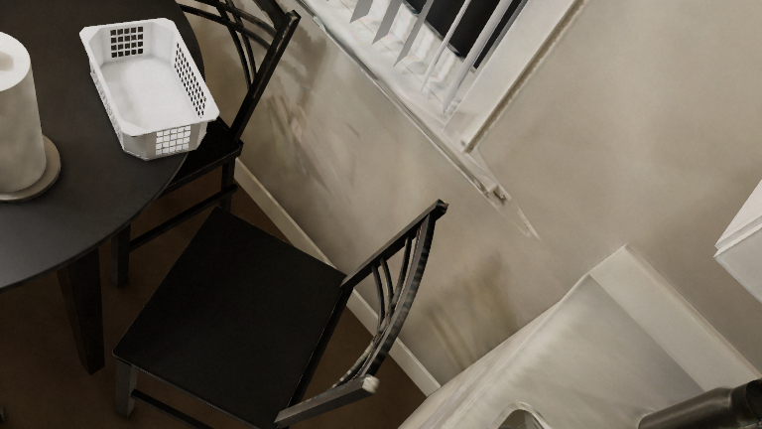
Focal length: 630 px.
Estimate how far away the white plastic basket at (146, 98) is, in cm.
131.3
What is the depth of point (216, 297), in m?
1.499
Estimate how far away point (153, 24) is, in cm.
134.4
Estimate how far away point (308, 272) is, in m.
1.618
